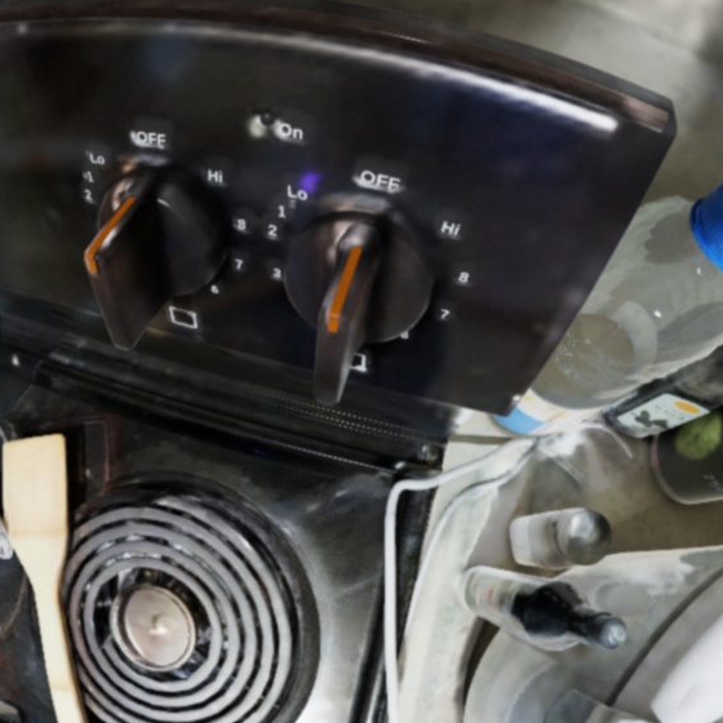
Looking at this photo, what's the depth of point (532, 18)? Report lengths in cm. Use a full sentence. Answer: The depth of point (532, 18) is 16.9 cm.
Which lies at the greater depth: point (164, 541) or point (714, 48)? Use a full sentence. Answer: Depth comparison of point (164, 541) and point (714, 48): the farther is point (164, 541).
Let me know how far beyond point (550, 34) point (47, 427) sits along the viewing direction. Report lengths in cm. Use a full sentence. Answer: How much farther point (47, 427) is than point (550, 34) from the camera: 18.4 cm.
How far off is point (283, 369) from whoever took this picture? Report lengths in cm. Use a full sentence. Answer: The image puts point (283, 369) at a depth of 30.3 cm.
